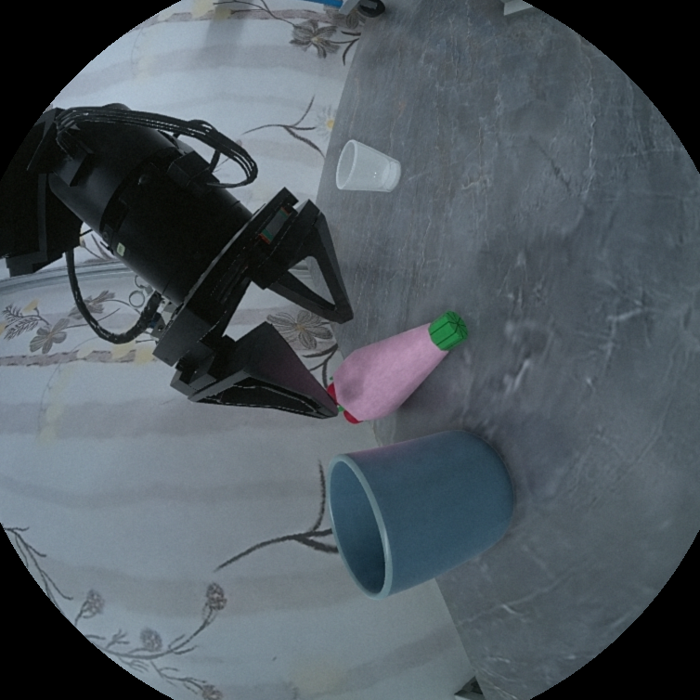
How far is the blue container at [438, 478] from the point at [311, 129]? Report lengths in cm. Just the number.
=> 57.3
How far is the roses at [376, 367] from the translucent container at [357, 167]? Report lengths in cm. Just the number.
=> 14.9
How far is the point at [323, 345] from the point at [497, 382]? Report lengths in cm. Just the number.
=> 31.3
